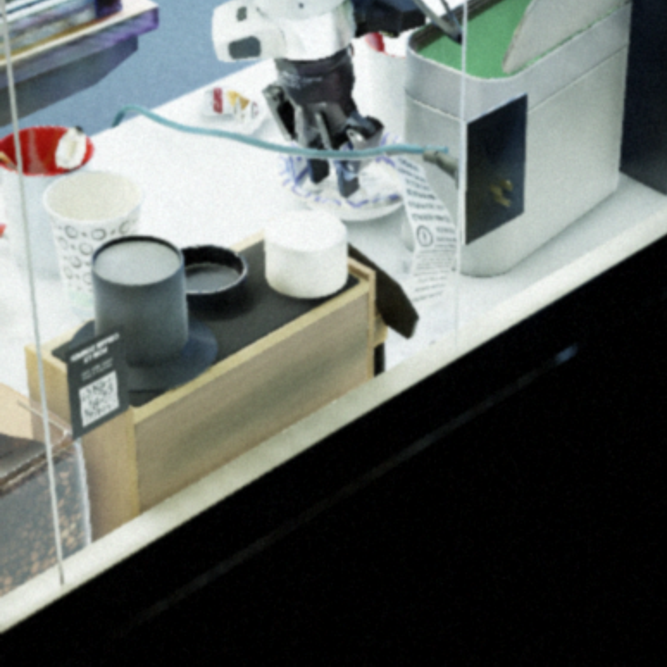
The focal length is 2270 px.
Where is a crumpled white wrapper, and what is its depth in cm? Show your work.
Position in the image: (216, 99)
Edges: (203, 94), (261, 121)
Size in the image = sqrt((261 - 203)**2 + (121 - 94)**2) = 64 px
True size ~ 6.9 cm
Distance = focal length * true size / size in the image = 2270 * 6.9 / 64 = 244.7 cm
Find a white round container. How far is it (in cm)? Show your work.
Position in the image: (317, 269)
Edges: (265, 254), (346, 254)
Size in the image = 346 - 265 = 81 px
True size ~ 6.2 cm
Distance = focal length * true size / size in the image = 2270 * 6.2 / 81 = 173.8 cm
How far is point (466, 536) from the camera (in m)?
1.874
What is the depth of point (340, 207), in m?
2.164
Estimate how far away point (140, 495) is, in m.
1.678
